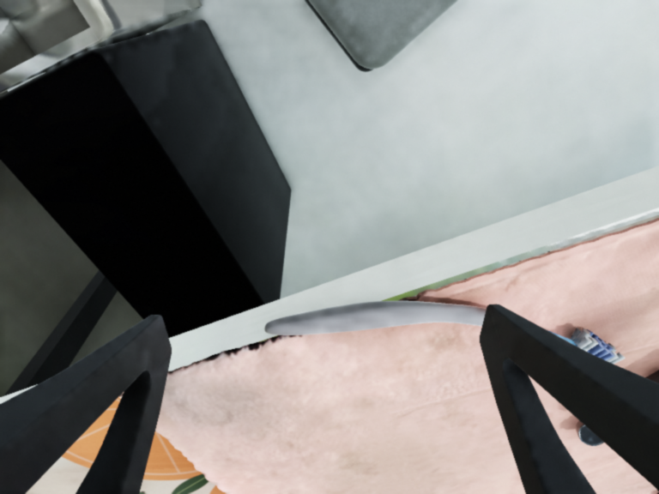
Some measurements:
1. How far does the long curved grey utensil at pixel (365, 320) lie from the point of view of this shot? Tell me briefly.
Roughly 197 mm.
2. What depth would a depth sensor at the camera report for the black rectangular box at pixel (164, 119)? Tell me briefly.
Somewhere near 474 mm.
3. What's the range from the camera to the spot at pixel (395, 43)? Tell me briefly.
Maybe 639 mm.
